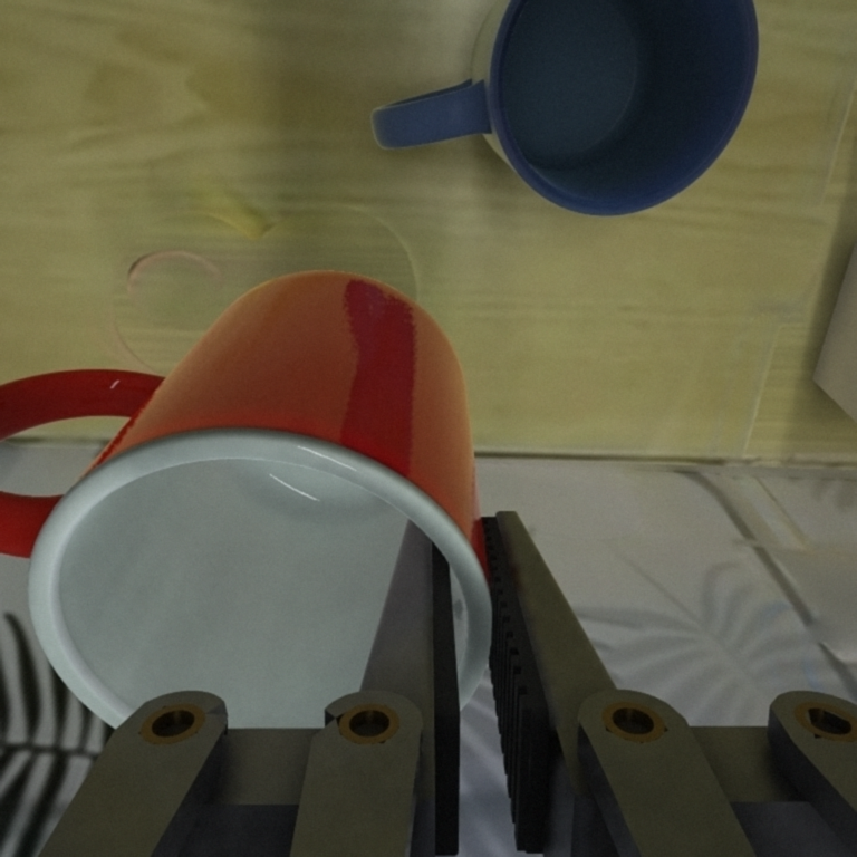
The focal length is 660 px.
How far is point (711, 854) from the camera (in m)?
0.051
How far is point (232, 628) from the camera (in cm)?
15.8
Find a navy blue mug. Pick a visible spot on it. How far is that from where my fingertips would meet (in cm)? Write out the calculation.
Where the fingertips would meet: pixel (463, 565), depth: about 13.7 cm
Navy blue mug: pixel (538, 84), depth: about 27.6 cm
Forward = object depth - fingertip depth = 27.6 - 13.7 = 13.9 cm
Right of the fingertips: about 3.9 cm
Down from the fingertips: about -17.2 cm
Straight-line distance = sqrt(forward^2 + right^2 + down^2) = sqrt(13.9^2 + 3.9^2 + (-17.2)^2) = 22.5 cm
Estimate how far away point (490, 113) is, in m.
0.207
